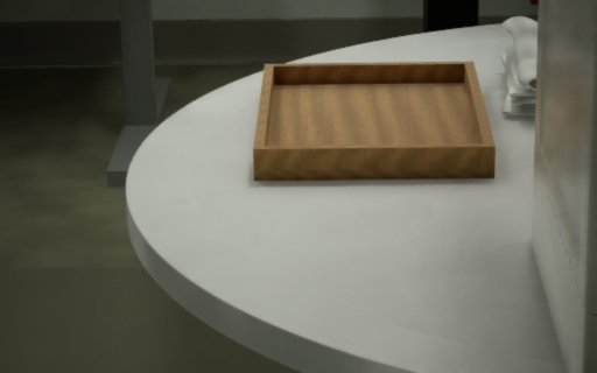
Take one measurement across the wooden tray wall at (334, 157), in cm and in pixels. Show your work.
Physical size ≈ 17.2 cm
Opposite edges: (253, 157), (483, 157)
Size in the image = 483 - 253 = 230 px
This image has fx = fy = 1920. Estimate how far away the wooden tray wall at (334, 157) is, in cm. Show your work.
Distance from the camera = focal length × physical size / size in the image = 1920 × 17.2 / 230 = 143.6 cm
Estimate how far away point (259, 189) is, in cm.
142.1
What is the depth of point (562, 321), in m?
1.127
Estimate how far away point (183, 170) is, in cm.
146.5
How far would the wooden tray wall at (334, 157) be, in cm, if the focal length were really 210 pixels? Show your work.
Distance from the camera = focal length × physical size / size in the image = 210 × 17.2 / 230 = 15.7 cm
